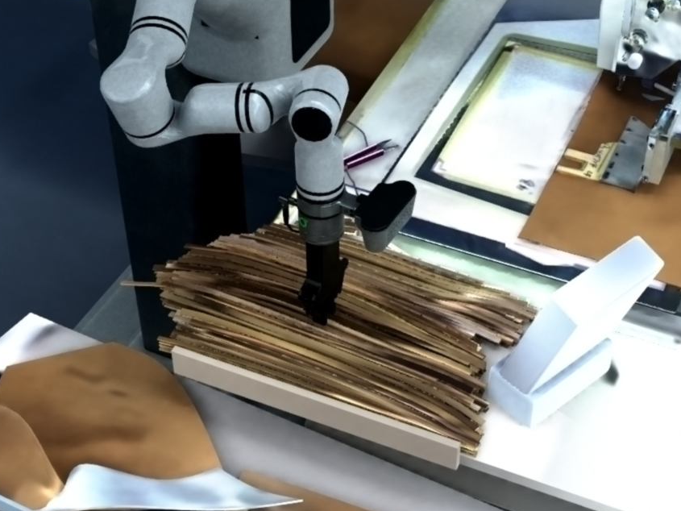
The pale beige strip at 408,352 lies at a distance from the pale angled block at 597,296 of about 31 centimetres.
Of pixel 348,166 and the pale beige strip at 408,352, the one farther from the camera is pixel 348,166.
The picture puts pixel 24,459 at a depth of 162 centimetres.
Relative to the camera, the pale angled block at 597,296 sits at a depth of 153 centimetres.
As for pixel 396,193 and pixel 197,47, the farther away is pixel 197,47.
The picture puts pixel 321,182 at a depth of 160 centimetres.
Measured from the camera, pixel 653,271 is 157 centimetres away.
